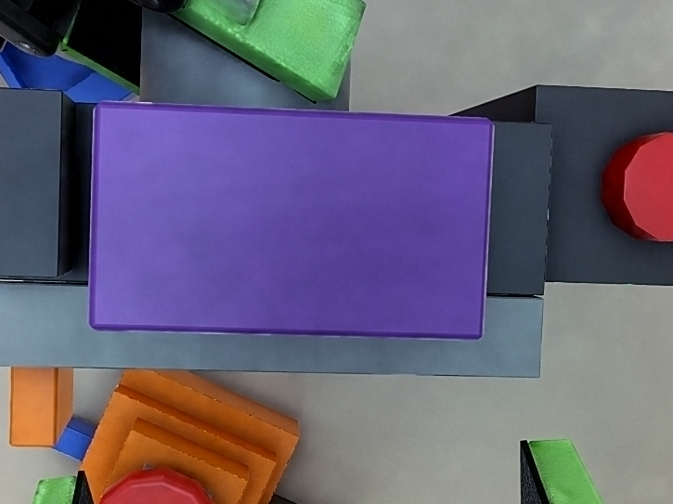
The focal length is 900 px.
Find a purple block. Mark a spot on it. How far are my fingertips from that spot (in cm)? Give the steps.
Where the fingertips would meet: at (306, 475), depth ≈ 16.1 cm
Purple block: at (293, 231), depth ≈ 10.2 cm
Forward = object depth - fingertip depth = 10.2 - 16.1 = -5.9 cm
Right of the fingertips ≈ -0.5 cm
Down from the fingertips ≈ -4.2 cm
Distance = √(forward² + right² + down²) = √((-5.9)² + (-0.5)² + (-4.2)²) = 7.3 cm
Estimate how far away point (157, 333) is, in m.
0.163
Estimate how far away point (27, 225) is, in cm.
14.3
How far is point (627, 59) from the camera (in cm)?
44.5
